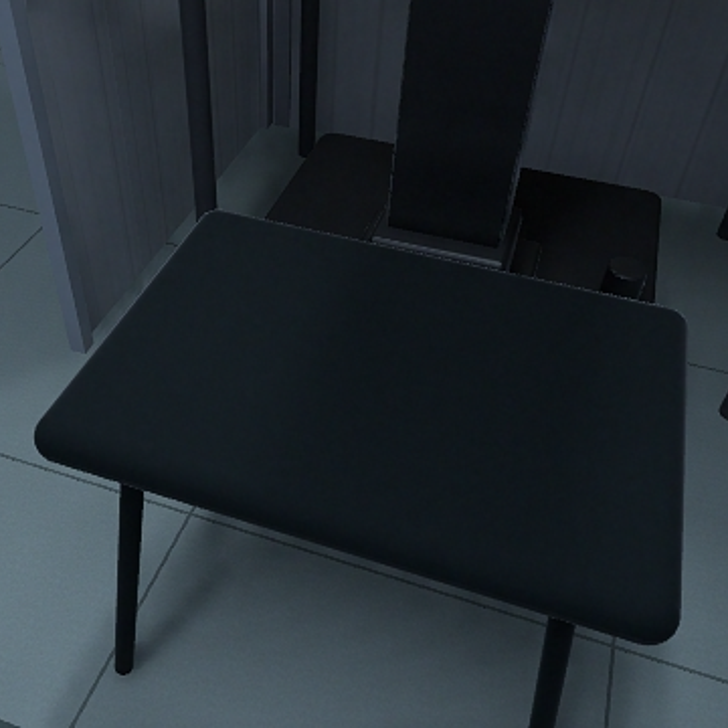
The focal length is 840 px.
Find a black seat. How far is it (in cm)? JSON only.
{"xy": [255, 330], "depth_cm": 83.1}
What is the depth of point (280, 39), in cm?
190.5
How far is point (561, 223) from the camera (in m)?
1.285
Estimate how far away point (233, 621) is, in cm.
109.6
